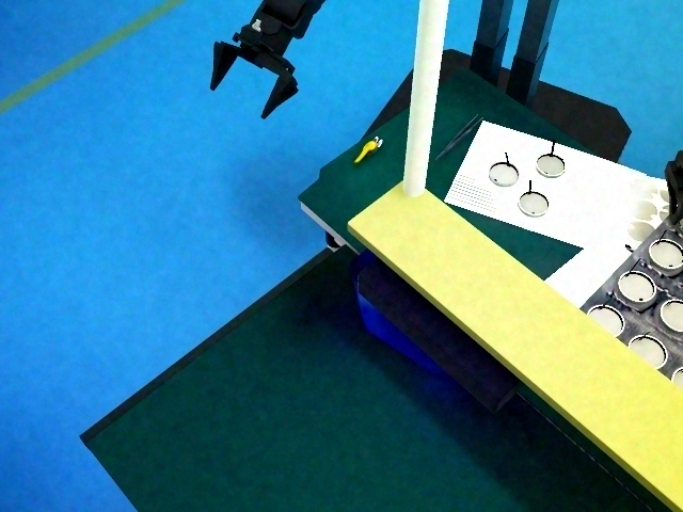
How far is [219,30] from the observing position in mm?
2620

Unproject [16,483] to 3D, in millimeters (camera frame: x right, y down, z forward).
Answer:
(-736, 516, 1765)

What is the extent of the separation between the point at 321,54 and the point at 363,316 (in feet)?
5.418

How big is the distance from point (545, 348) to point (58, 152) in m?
1.849

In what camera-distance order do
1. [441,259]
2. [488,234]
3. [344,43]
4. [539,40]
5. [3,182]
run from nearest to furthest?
1. [441,259]
2. [488,234]
3. [539,40]
4. [3,182]
5. [344,43]

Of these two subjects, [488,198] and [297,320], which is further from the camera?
[488,198]

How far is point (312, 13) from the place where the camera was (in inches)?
51.21

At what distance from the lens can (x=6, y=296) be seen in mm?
2043

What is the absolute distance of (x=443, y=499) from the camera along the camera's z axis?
0.942 metres

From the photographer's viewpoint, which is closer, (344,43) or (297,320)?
(297,320)

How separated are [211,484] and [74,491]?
3.111 ft

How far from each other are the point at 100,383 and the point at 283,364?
1011 mm

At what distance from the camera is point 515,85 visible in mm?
1742

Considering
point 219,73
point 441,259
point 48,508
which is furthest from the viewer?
point 48,508

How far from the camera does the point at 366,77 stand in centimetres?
248.9

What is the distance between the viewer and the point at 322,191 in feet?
3.968

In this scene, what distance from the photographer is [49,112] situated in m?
2.413

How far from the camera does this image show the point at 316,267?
1.131 metres

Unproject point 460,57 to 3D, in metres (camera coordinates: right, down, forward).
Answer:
(0.335, -0.560, 2.193)

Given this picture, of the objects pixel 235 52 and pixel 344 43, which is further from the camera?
pixel 344 43

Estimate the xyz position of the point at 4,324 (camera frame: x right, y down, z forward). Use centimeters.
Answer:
(-86.2, 17.6, 199.5)

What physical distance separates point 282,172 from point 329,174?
1.061 metres

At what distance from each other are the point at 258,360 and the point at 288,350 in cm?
4.2
